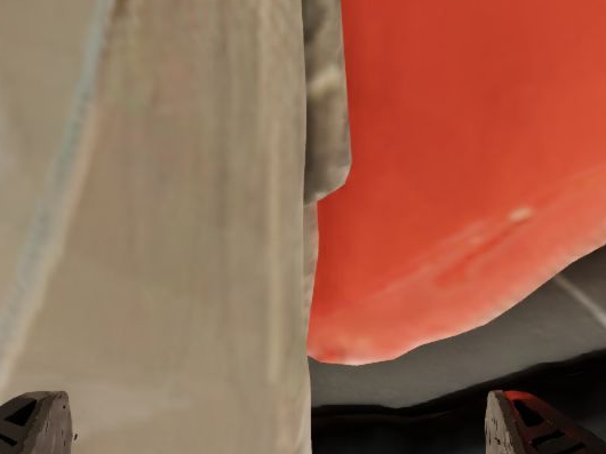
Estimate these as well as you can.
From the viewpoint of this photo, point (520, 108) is 20.4cm away.
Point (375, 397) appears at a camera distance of 31.9cm.
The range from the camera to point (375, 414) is 32.1cm.
